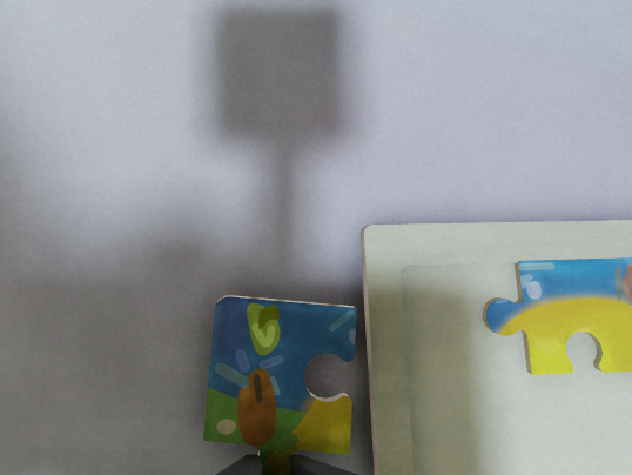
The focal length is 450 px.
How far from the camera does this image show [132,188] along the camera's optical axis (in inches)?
4.71

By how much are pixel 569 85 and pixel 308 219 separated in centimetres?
8.9

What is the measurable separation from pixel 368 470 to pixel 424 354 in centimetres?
3.3

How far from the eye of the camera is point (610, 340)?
141mm

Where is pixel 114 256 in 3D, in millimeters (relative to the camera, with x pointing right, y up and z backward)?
(-57, -5, -119)

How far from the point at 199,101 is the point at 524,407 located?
0.120 metres

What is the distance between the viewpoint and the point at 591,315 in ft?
0.458

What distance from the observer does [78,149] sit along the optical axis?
11.6cm

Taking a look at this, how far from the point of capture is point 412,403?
0.133 meters

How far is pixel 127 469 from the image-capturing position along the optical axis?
122 mm

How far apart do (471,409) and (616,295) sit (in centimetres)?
5.0

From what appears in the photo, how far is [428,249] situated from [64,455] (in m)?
0.111

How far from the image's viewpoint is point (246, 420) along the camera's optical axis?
100 millimetres

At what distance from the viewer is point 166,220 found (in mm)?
122

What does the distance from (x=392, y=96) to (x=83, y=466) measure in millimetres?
132

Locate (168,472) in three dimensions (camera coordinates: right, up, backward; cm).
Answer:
(-4.0, -5.9, -12.4)

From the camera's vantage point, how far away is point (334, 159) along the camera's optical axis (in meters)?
0.130

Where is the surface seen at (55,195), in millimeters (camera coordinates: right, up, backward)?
(-75, 12, -115)
